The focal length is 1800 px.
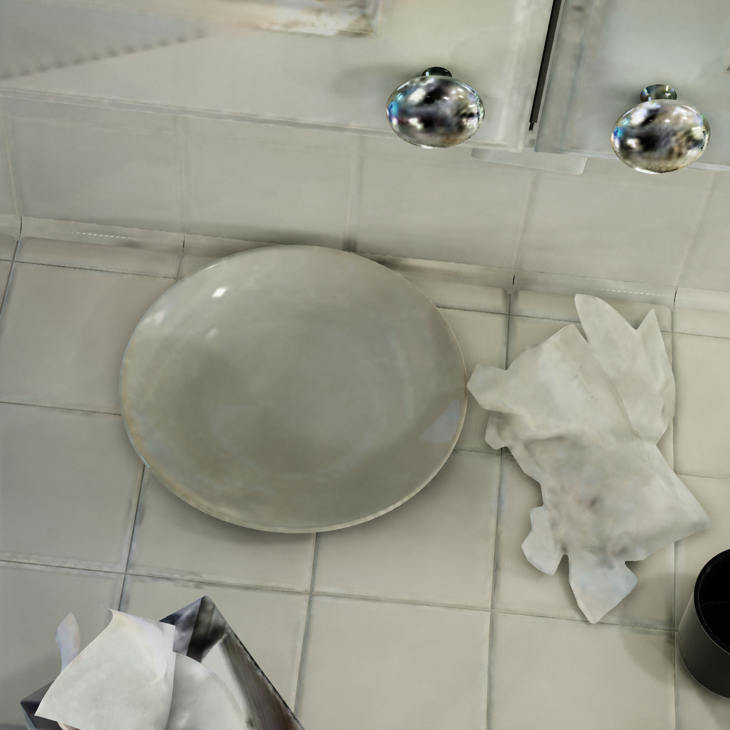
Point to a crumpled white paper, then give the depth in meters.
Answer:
(611, 371), 1.151 meters

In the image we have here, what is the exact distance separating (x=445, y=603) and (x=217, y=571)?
0.459ft

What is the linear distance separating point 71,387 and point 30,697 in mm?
301

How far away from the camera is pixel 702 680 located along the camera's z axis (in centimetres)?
106.1

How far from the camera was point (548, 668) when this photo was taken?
1072 mm

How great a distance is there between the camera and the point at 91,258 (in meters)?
1.220

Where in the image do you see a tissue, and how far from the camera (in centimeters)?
(118, 673), 87.8 centimeters

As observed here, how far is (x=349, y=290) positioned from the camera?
46.92 inches

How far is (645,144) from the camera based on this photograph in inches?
24.05

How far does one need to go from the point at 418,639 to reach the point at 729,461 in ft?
0.797

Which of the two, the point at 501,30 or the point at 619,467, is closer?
the point at 501,30

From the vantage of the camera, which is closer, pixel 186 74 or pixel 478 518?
pixel 186 74

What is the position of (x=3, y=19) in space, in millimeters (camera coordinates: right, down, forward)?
(-126, -120, 624)

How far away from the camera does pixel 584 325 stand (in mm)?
1147

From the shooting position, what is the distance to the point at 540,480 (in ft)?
3.716

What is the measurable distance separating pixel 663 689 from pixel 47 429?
0.415 m

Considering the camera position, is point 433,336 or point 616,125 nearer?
point 616,125

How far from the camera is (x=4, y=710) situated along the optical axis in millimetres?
1034

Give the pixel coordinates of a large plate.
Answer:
(236, 390)

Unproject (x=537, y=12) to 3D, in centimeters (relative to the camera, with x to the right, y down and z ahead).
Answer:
(5.8, -11.9, 60.6)
